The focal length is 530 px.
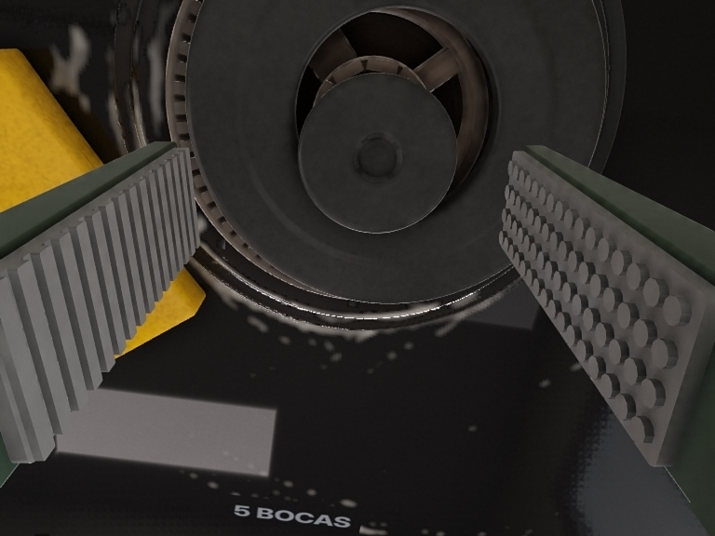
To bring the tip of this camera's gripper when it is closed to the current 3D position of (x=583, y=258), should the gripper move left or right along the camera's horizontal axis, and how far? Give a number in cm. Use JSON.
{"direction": "right", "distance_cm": 3.5}

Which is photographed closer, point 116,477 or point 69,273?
point 69,273

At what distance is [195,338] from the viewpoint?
0.25 metres

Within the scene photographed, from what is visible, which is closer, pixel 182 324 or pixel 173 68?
pixel 173 68

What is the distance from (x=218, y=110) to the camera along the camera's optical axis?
0.17m

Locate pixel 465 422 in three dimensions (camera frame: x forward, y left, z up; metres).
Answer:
(0.266, -0.055, -0.077)

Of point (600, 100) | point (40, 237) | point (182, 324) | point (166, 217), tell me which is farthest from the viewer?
point (182, 324)

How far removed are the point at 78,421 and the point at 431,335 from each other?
0.18 meters

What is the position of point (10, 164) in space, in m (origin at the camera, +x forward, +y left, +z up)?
(0.194, 0.127, 0.038)

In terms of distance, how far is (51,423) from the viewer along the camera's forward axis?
62 mm

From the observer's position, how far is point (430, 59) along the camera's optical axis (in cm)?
17.8

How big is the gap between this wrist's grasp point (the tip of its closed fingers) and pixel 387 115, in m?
0.06

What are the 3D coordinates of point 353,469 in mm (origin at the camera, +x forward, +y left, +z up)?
(278, 2, -106)

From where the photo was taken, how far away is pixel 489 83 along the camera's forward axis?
0.18 m

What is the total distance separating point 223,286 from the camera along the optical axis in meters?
0.23

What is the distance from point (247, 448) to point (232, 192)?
0.15 metres

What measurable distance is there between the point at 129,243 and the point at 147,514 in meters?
0.26

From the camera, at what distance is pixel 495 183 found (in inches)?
7.19

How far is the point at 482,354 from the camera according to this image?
25.0cm

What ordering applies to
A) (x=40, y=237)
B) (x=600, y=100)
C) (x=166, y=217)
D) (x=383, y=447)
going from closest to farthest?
(x=40, y=237), (x=166, y=217), (x=600, y=100), (x=383, y=447)

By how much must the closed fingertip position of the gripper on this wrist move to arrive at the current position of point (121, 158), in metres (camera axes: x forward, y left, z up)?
(-0.024, 0.041, 0.003)

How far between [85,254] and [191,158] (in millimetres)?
126

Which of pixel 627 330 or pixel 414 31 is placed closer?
pixel 627 330

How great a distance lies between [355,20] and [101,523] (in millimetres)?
288

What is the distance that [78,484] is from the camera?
0.28m

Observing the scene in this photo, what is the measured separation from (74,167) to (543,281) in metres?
0.18

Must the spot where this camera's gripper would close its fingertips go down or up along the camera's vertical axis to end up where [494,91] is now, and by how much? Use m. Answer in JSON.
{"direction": "up", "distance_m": 0.041}
